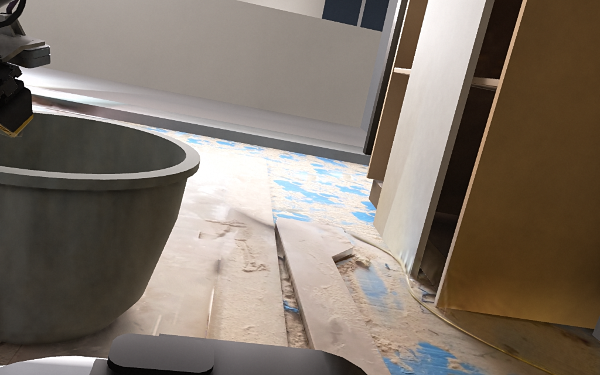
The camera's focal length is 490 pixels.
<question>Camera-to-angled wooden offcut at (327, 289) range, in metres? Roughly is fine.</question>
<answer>1.2</answer>
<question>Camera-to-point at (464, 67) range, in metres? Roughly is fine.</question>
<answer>1.3</answer>
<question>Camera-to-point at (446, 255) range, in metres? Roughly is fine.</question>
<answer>1.4</answer>
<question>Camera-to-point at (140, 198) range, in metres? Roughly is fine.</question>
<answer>0.7</answer>
